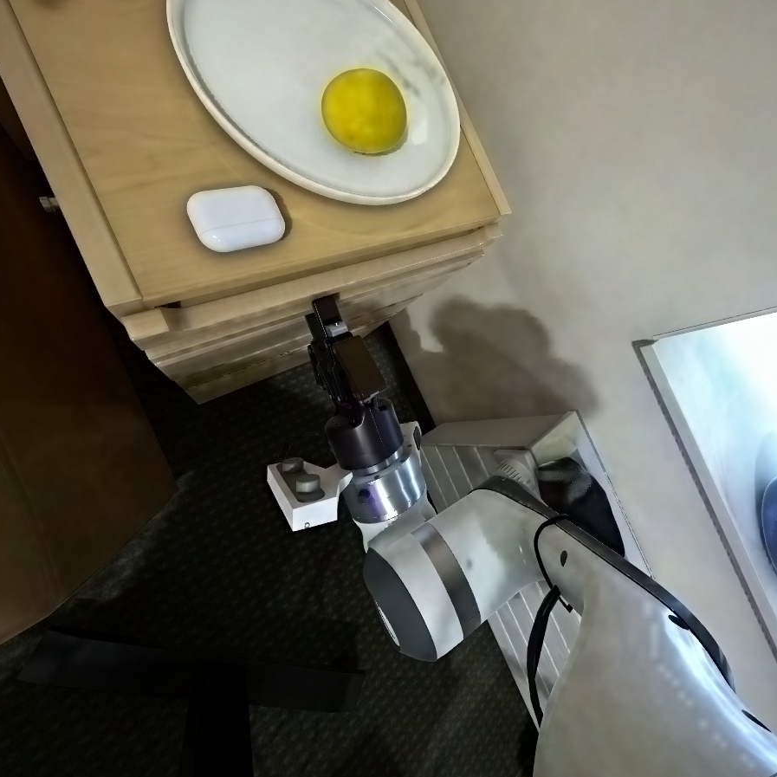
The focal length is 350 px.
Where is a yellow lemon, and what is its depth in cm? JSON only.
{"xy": [369, 117], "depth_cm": 28.9}
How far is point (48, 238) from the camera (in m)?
0.56
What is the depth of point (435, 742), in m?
0.93
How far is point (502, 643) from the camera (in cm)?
87.3
